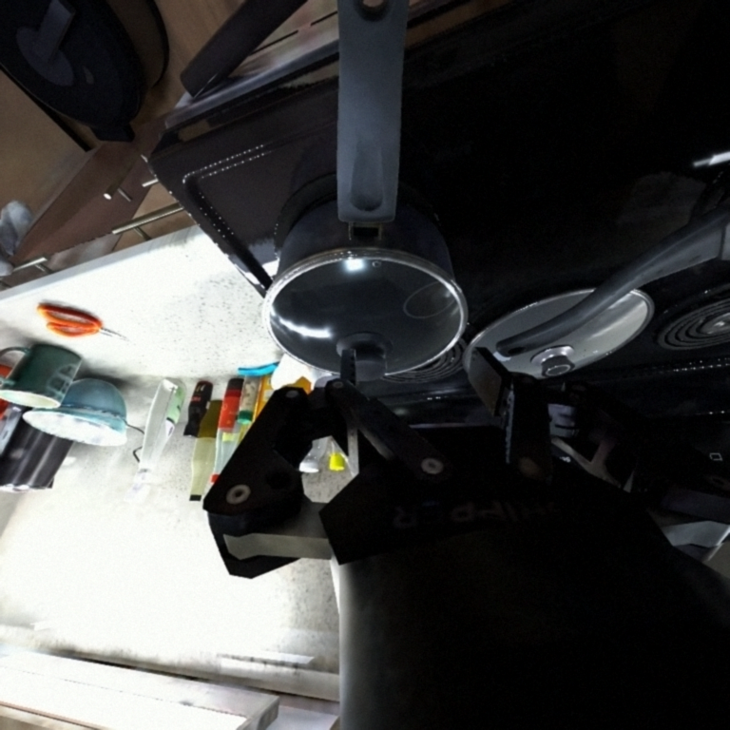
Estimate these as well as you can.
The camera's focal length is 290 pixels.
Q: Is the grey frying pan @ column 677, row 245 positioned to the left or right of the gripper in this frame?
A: right
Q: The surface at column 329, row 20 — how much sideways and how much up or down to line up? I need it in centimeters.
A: left 5.4 centimeters, up 22.7 centimeters
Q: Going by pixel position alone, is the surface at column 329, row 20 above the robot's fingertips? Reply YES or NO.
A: YES
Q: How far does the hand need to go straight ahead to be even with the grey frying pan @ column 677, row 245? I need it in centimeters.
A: 9.0 centimeters
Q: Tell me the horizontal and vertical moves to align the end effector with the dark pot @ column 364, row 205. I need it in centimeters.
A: left 2.7 centimeters, up 8.3 centimeters
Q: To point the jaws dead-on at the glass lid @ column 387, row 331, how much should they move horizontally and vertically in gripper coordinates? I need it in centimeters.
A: left 0.6 centimeters, down 1.4 centimeters
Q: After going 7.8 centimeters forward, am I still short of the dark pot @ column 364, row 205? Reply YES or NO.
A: NO
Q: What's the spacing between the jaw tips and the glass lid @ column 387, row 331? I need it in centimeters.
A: 8.8 centimeters
